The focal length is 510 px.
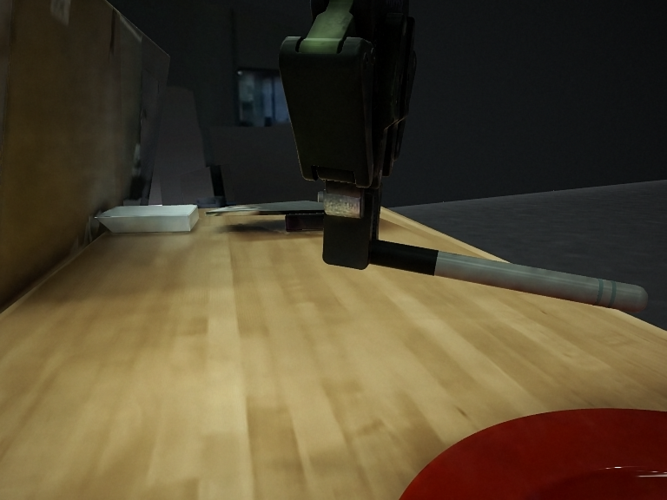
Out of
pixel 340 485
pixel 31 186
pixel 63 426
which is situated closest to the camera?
pixel 340 485

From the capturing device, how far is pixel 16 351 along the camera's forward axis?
0.416m

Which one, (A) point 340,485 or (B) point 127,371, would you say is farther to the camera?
(B) point 127,371

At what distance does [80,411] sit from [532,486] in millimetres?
267

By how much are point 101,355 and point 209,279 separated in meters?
0.219

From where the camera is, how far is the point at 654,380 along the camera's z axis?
0.353 m

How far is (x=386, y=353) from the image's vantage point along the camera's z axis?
0.402 m

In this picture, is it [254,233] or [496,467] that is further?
[254,233]

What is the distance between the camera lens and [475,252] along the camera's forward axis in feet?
2.430

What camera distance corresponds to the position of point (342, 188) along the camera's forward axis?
0.687 ft

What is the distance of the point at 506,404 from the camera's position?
1.064 feet

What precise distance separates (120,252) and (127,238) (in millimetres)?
114

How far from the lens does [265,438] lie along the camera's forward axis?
0.957 ft

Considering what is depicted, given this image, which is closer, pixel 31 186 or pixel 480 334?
pixel 480 334

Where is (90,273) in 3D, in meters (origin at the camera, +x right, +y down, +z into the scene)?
(-0.310, 0.031, 0.653)

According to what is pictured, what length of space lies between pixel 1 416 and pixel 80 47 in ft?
1.749

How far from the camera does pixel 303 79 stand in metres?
0.161

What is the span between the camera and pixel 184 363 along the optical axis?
0.391 metres

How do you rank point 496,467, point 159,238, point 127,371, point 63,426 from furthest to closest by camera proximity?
point 159,238 → point 127,371 → point 63,426 → point 496,467

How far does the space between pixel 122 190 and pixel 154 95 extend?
0.388 meters

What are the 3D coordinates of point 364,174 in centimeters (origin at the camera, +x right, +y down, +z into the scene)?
(1.1, -2.8, 18.8)

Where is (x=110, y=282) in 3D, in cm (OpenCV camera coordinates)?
(-26.7, 3.9, 61.2)

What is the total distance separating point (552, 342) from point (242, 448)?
27.0 cm
